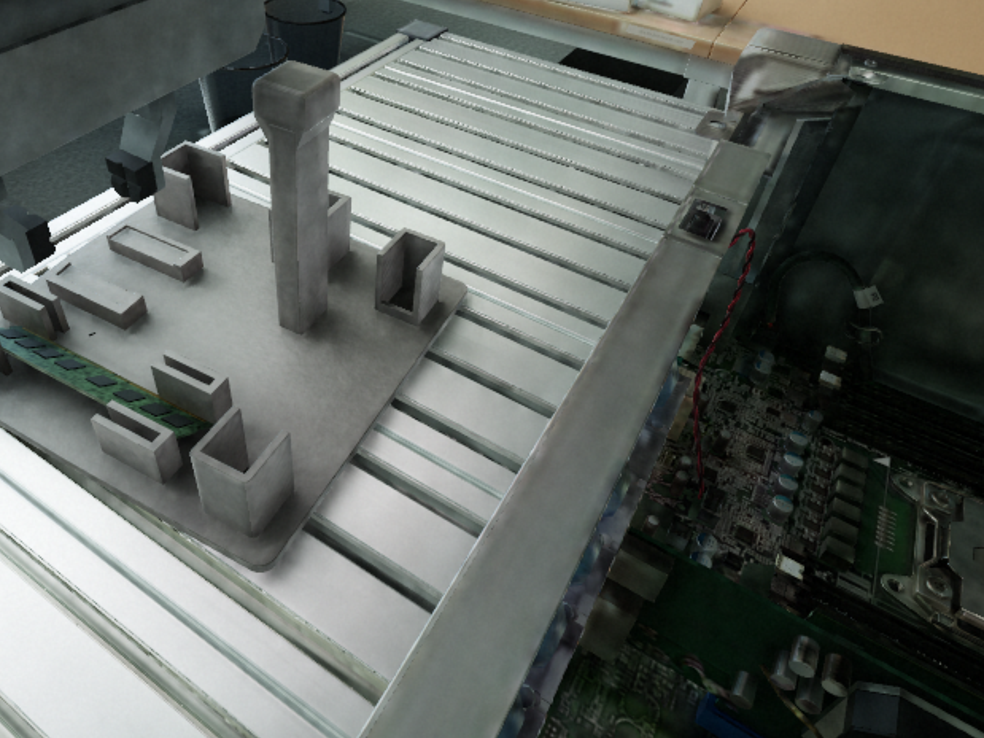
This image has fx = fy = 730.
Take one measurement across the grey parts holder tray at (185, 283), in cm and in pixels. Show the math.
Physical size ≈ 19.4 cm
Edge pixels: (82, 474), (332, 122)
Apparent size = √((332 − 82)² + (474 − 122)²) = 432 px
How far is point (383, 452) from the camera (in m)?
0.34
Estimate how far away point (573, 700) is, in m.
0.24
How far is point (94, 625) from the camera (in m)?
0.29
